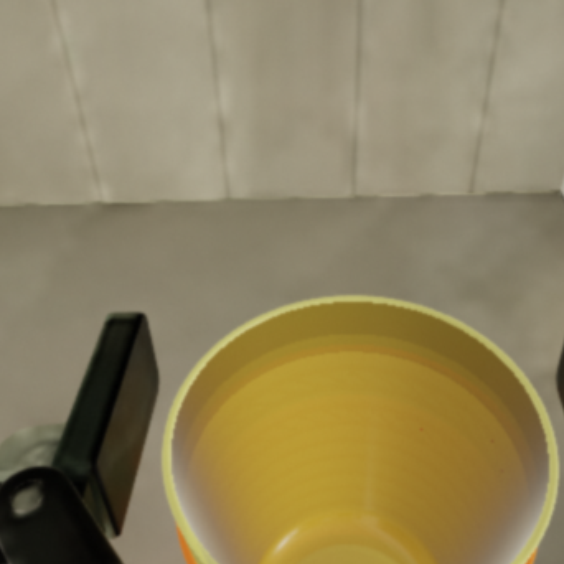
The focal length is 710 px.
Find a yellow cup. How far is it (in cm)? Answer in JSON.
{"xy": [272, 451], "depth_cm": 18.6}
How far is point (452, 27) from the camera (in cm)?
31.8
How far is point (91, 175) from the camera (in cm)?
35.7
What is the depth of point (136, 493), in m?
0.242
